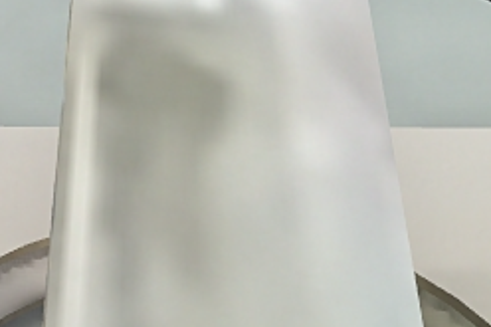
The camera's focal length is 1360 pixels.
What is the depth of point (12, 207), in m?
0.179
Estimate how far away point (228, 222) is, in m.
0.118
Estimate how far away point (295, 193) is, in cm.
12.2
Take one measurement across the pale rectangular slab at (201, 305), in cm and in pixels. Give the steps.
True size ~ 3.1 cm
Endpoints: (43, 305), (419, 305)
Size in the image = 419 - 43 = 376 px
